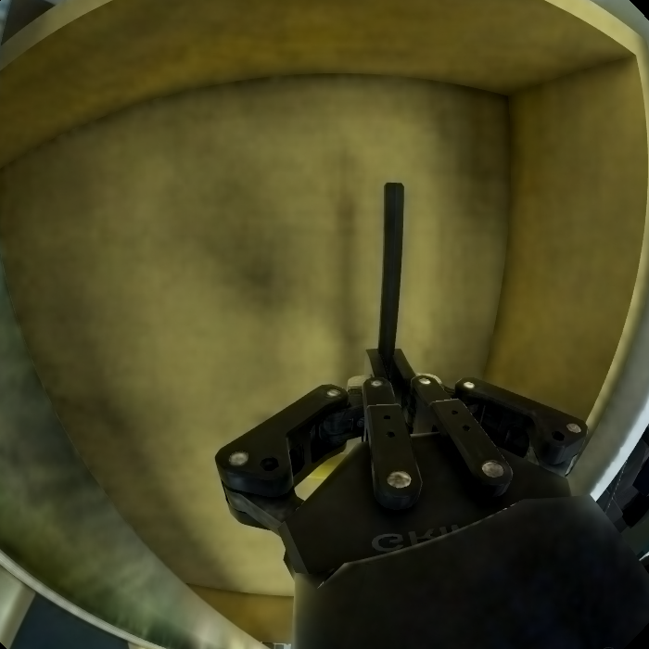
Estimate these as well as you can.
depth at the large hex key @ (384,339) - 15.0 centimetres
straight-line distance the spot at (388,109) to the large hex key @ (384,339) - 12.1 centimetres
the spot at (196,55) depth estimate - 8.6 centimetres
